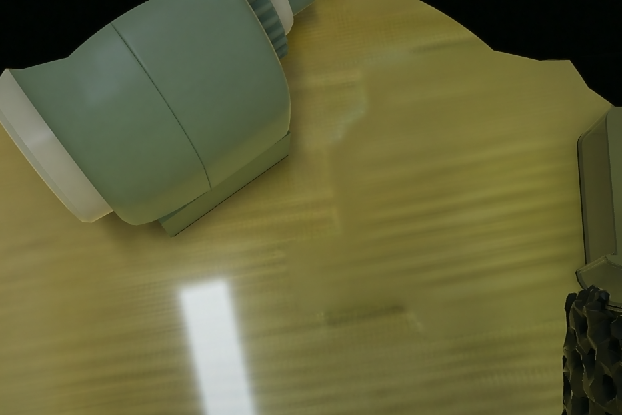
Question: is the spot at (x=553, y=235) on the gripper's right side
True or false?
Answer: True.

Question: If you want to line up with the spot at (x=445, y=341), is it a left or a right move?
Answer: Right.

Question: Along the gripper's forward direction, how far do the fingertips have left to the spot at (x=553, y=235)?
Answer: 13.7 cm.

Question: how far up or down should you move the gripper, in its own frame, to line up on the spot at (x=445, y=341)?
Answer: 6.9 cm down.

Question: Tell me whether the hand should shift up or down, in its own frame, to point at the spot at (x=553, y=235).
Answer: Down.

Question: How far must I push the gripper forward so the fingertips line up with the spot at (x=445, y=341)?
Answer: 11.8 cm.

